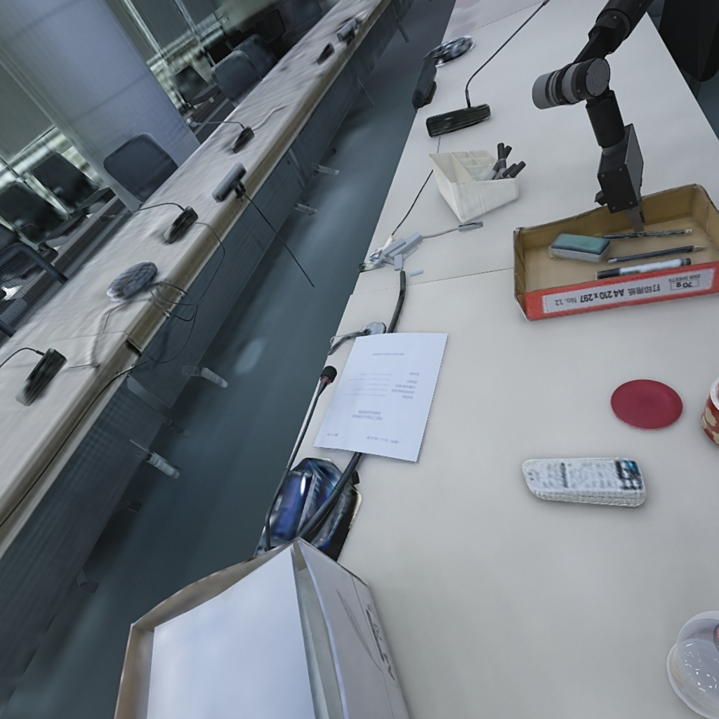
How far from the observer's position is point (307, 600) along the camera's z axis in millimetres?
487

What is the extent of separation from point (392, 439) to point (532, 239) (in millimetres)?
552

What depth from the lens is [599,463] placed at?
0.594m

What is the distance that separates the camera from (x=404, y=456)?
2.447 feet

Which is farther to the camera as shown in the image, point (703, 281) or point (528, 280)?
point (528, 280)

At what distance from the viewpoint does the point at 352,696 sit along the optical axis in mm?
383

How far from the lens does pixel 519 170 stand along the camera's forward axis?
3.495 ft

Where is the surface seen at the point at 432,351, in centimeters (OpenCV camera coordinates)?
(15.1, -1.7, 88.2)

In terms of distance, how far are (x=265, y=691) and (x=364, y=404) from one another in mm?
511

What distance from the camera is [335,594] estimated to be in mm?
480

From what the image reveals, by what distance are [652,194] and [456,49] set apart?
167.6cm

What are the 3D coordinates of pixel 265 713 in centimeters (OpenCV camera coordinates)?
(-8.5, 32.1, 38.6)

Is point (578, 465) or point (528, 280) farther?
point (528, 280)

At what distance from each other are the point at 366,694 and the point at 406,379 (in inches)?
20.82

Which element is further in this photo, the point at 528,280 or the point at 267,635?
the point at 528,280

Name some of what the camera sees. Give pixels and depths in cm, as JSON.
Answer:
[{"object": "red round coaster", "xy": [642, 397], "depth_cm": 65.1}, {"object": "white paper sheet", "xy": [392, 425], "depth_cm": 79.2}]

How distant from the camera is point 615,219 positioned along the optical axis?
0.876 m

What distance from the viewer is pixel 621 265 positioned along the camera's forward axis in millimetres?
831
